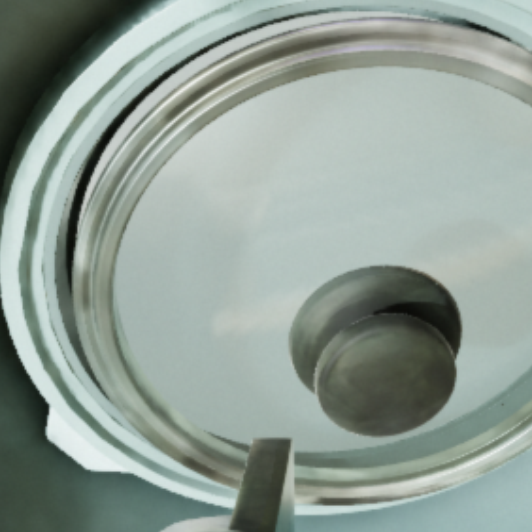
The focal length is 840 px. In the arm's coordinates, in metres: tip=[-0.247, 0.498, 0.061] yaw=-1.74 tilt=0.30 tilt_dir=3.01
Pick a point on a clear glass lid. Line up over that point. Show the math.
Clear glass lid: pixel (421, 325)
Where the gripper would land: (459, 238)
Error right in the image ≈ -0.012 m
Error up in the image ≈ -0.016 m
Image right, in the arm's axes = (cos(yaw), sin(yaw)) = (cos(-1.74), sin(-1.74)) = (-0.168, -0.986)
Image up, in the arm's axes = (-sin(yaw), cos(yaw)) = (0.986, -0.168)
Move = error right × image right + error up × image up = -0.012 × (-0.168, -0.986) + (-0.016) × (0.986, -0.168) = (-0.014, 0.015) m
Goal = tip + move = (-0.247, 0.498) + (-0.014, 0.015) = (-0.261, 0.513) m
Length of the move = √((-0.014)² + 0.015²) = 0.021 m
Lined up already (within 0.02 m)? 0.021 ≥ 0.02, so no
